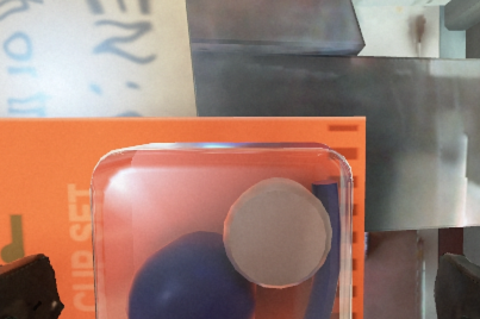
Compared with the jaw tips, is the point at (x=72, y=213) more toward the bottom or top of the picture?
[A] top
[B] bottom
A
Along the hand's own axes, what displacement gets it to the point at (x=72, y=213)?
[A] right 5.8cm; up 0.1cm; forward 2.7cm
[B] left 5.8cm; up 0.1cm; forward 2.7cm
B
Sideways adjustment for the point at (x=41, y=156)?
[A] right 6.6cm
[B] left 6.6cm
B
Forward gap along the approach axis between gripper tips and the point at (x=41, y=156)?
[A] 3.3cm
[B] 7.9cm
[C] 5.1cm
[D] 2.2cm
A
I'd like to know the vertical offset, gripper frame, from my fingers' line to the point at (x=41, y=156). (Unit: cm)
Up 1.8cm
